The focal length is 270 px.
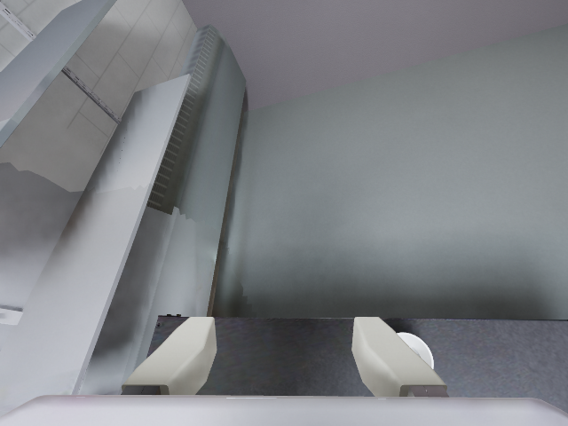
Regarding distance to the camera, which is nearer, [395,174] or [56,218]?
[56,218]

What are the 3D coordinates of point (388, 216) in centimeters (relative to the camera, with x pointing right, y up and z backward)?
(60.5, -1.8, -154.7)

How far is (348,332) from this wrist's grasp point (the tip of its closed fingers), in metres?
0.519

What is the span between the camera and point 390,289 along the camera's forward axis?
134.4 centimetres

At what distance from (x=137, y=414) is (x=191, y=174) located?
1332mm

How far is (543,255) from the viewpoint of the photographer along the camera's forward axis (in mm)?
1214

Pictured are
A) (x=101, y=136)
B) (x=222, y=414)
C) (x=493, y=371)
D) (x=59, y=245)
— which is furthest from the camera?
(x=101, y=136)

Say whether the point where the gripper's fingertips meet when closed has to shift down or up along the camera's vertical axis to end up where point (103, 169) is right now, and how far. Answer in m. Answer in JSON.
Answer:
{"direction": "up", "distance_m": 0.235}

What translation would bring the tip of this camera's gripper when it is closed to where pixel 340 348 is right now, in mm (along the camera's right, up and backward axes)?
(125, -231, -445)

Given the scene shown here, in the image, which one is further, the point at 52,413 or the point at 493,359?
the point at 493,359

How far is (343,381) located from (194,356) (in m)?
0.549

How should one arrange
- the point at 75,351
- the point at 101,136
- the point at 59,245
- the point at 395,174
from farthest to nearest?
the point at 395,174 > the point at 101,136 > the point at 59,245 > the point at 75,351

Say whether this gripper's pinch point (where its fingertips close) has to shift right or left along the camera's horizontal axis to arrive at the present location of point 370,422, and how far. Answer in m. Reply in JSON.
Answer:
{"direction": "right", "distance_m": 0.028}

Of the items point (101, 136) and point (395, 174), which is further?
point (395, 174)

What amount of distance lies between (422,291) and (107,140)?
1.565m

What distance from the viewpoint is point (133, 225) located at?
30.94 inches

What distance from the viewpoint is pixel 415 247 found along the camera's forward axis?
1.410 metres

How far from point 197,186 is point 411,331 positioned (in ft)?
3.732

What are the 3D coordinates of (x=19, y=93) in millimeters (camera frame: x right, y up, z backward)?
(-596, 269, -602)

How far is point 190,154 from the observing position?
135.4 cm

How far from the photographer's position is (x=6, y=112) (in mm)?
563

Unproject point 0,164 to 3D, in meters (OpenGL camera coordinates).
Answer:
(-0.801, 0.137, -0.754)

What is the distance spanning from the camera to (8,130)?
531 mm

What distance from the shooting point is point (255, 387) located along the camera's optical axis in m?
0.610

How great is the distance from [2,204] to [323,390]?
3.198 ft

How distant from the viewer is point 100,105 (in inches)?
42.26

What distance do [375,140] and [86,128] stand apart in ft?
5.367
